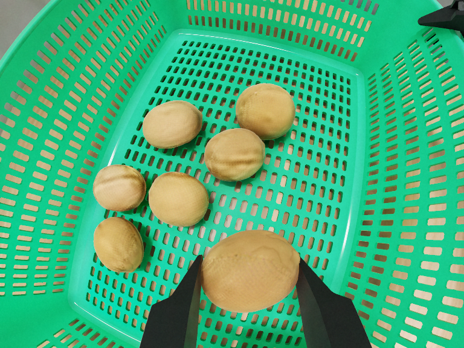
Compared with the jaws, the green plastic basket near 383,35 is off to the right.
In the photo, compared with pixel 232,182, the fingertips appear lower.
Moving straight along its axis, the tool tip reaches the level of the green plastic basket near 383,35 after 86 mm.
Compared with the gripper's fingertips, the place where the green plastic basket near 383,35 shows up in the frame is higher.
